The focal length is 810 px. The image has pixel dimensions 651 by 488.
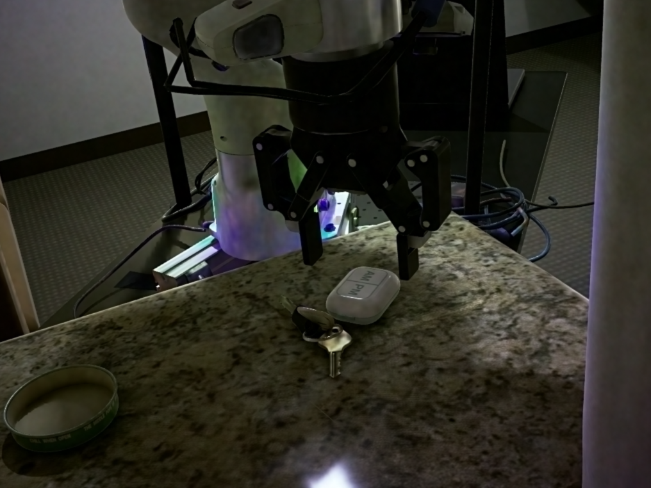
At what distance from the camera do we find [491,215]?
1.15 metres

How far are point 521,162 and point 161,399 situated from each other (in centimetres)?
98.7

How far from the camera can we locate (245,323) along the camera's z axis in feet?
2.03

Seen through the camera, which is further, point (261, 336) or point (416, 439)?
point (261, 336)

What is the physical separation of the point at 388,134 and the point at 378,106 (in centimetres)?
2.3

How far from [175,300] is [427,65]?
1.07m

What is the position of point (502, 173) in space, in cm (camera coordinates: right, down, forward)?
(28.9, -11.5, 132.3)

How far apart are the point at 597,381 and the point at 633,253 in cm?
7.6

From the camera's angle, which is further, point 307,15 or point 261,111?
point 261,111

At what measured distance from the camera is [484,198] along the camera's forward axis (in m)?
1.28

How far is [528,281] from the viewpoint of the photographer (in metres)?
0.63

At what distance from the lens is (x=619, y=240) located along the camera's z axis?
306 millimetres

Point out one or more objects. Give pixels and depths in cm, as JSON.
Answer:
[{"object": "green lid", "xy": [34, 418], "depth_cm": 53.9}, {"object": "keys", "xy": [315, 320], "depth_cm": 57.4}]

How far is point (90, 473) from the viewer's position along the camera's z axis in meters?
0.49

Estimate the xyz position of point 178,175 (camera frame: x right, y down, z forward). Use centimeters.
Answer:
(-24.4, -11.4, 134.0)

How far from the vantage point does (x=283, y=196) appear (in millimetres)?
603

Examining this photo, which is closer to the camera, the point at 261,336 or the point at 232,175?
the point at 261,336

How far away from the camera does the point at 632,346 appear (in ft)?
1.04
